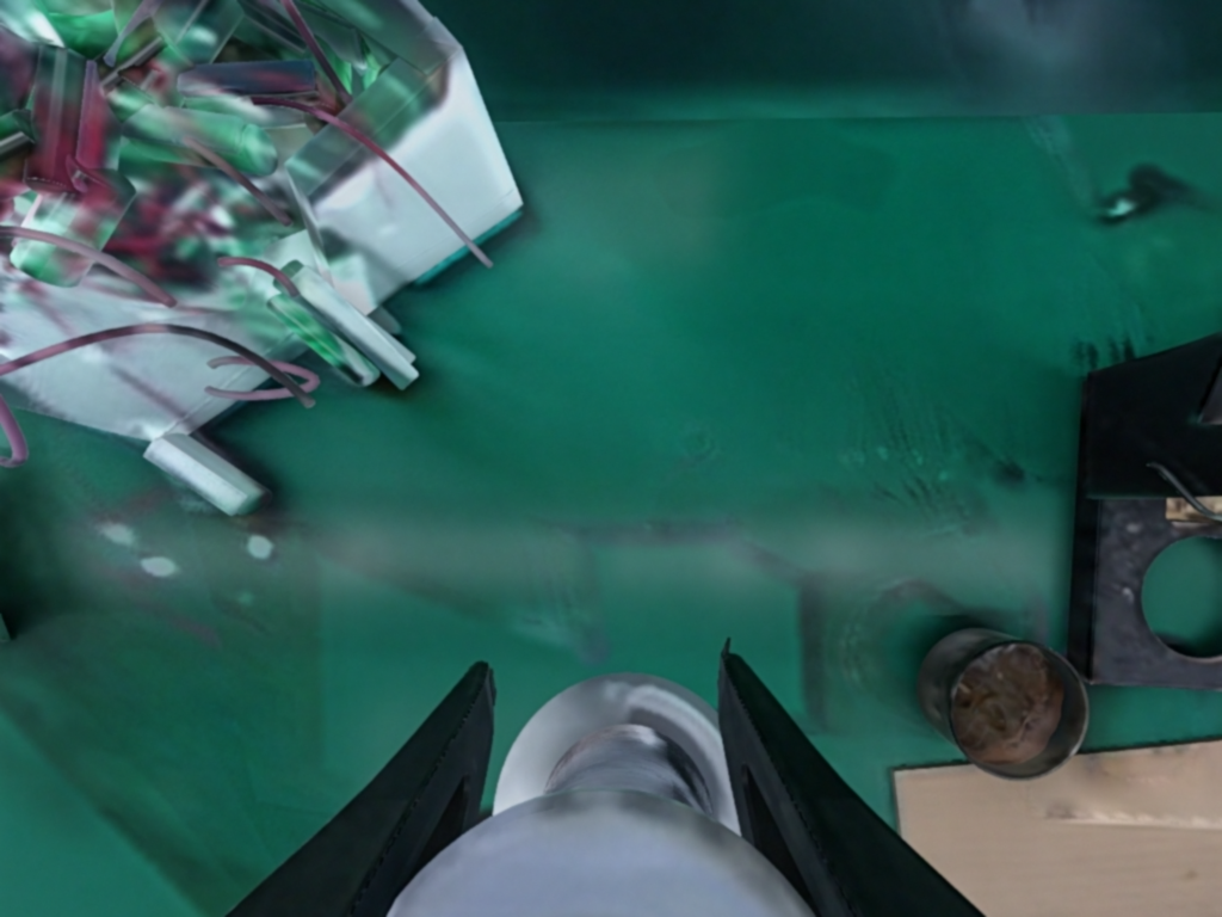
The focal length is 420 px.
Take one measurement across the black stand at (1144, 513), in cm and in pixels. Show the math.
Physical size ≈ 16.0 cm
Edges: (1144, 355), (1144, 686)
Size in the image = 686 − 355 = 331 px
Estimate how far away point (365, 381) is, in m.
0.222
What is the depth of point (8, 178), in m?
0.148
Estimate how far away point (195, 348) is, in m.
0.223
